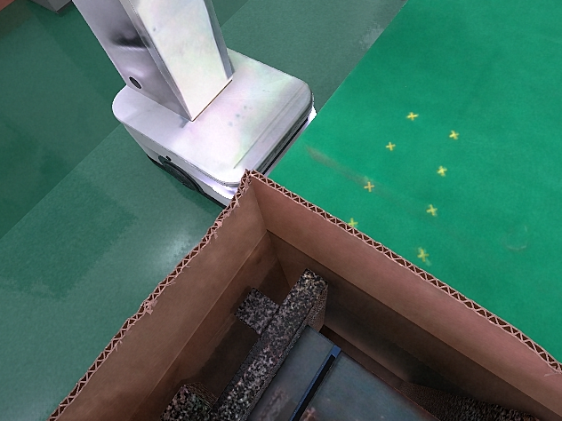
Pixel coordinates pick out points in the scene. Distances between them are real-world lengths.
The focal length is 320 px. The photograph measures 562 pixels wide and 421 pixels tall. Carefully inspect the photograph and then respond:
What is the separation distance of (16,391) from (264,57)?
1.678 metres

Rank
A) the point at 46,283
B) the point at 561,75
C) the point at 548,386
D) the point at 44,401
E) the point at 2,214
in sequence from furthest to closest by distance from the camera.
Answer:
the point at 2,214 > the point at 46,283 > the point at 44,401 > the point at 561,75 > the point at 548,386

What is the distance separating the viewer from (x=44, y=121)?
160.4 cm

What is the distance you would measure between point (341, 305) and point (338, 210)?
0.143 metres

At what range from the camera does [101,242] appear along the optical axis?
128.9 centimetres

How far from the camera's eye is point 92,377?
206mm

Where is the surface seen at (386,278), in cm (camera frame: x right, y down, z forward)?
(8.2, 5.3, 25.2)

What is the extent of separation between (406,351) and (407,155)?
0.912 ft

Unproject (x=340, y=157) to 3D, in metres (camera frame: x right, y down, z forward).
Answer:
(0.087, -0.077, 0.474)

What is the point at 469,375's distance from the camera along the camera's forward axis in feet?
1.146

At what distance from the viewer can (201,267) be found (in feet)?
0.877

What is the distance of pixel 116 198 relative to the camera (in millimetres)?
1369

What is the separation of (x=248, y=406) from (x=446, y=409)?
33.5 centimetres

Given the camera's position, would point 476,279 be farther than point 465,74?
No

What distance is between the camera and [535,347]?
0.186 metres

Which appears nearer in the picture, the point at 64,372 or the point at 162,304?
the point at 162,304

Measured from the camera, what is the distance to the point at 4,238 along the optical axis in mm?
1346

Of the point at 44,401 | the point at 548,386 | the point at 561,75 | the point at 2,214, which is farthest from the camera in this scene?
the point at 2,214

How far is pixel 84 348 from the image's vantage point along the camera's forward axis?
112.6cm

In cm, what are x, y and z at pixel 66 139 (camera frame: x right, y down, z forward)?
(-101.3, -33.4, 153.7)

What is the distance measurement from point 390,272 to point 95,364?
205 millimetres

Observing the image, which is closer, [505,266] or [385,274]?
[385,274]

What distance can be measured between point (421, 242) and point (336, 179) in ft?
0.455
